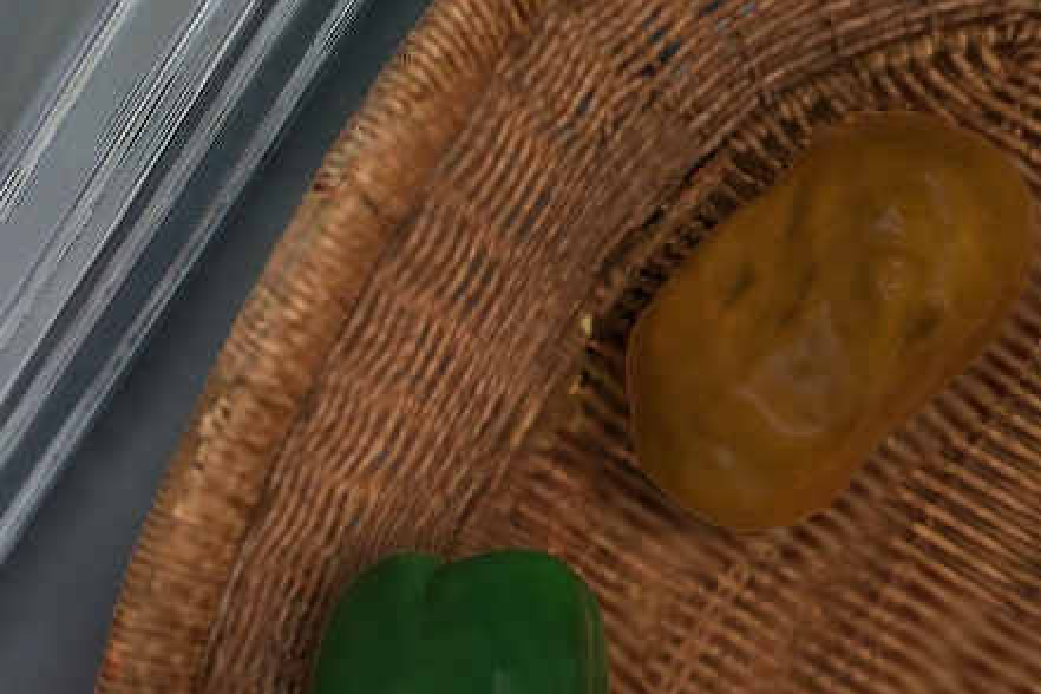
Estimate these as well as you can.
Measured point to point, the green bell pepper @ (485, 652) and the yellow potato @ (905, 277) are 10.5 centimetres apart.
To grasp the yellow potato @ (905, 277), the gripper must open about 5.9 centimetres.
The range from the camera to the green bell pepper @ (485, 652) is 24.3 centimetres.
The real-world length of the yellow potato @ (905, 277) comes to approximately 9.1 centimetres.
